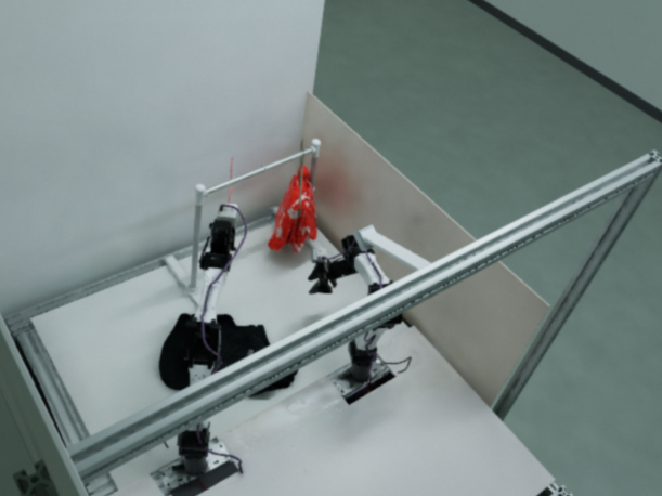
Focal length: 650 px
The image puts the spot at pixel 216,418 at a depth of 2.0 meters.
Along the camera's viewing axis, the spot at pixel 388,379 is 2.2 meters out.
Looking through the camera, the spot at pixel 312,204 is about 2.4 meters away.
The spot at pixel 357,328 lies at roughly 1.0 meters from the camera.
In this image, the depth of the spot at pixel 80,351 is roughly 2.1 meters.
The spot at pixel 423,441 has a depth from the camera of 2.1 meters.
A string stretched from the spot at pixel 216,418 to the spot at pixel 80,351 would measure 0.5 meters.
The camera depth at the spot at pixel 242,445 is 2.0 meters.
